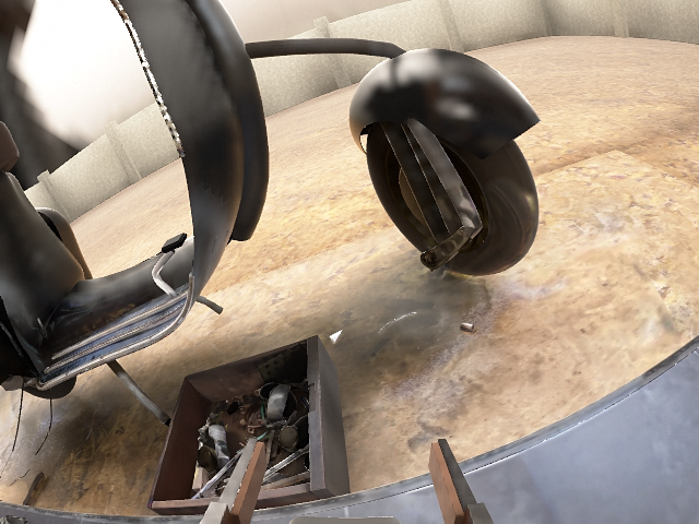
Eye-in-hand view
Check whether the distance from the camera to the curved metal band seen at 280,392 exceeds 900 millimetres.
no
How far is it from the curved metal band seen at 280,392 over to point 323,354?
Estimated: 105 millimetres.
What's the depth of point 98,297 in this frame?
Its depth is about 643 millimetres.
How long would a straight line from point 264,218 to point 163,412 be?
It's about 1056 millimetres.
From the camera, how far is point 323,354?
634 millimetres, roughly.
Work out how far point 209,116 is from the camera's viewpoint.
The camera is 420 millimetres from point 209,116.
Which one is more in the foreground, point 163,412 or point 370,519?
Point 370,519 is closer.
Point 419,130 vs point 264,218, which is nearer the lens?
Point 419,130 is closer to the camera.
